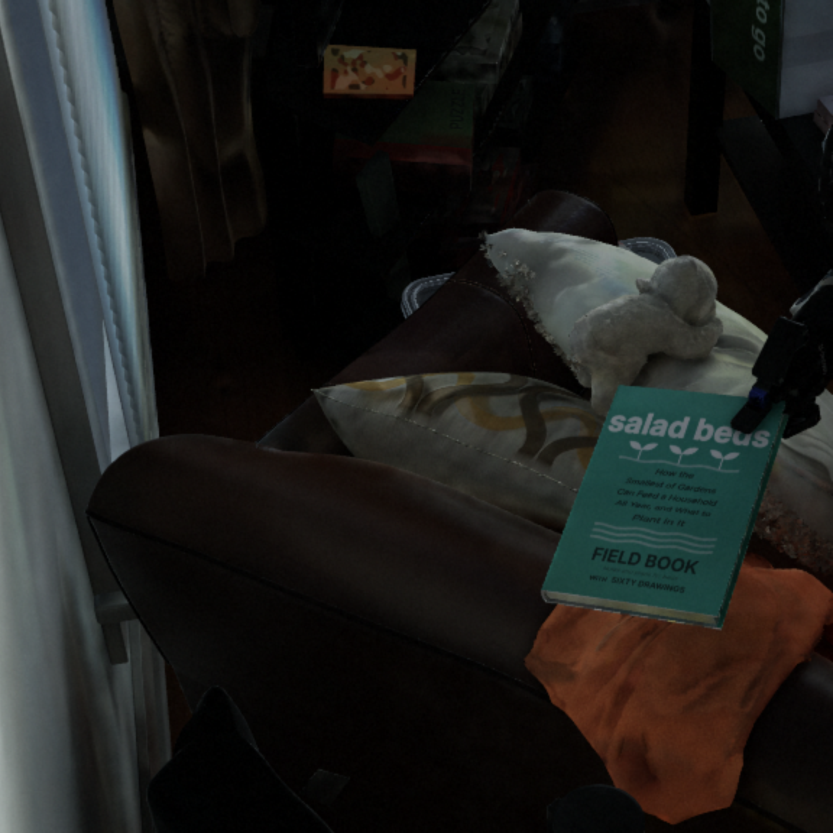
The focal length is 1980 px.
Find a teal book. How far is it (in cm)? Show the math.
Location: (655, 490)
Opposite edges: (584, 476), (753, 529)
Apparent size = √((753 - 584)² + (529 - 476)²) = 177 px
Actual size ≈ 16.1 cm
Depth = focal length × actual size / apparent size = 1980 × 16.1 / 177 = 180.1 cm
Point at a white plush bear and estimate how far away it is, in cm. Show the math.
Location: (618, 356)
Opposite edges: (577, 372), (717, 290)
Apparent size = √((717 - 577)² + (372 - 290)²) = 162 px
Actual size ≈ 17.0 cm
Depth = focal length × actual size / apparent size = 1980 × 17.0 / 162 = 207.8 cm
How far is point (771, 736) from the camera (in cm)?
172.0
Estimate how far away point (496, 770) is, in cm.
200.2
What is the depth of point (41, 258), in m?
2.01
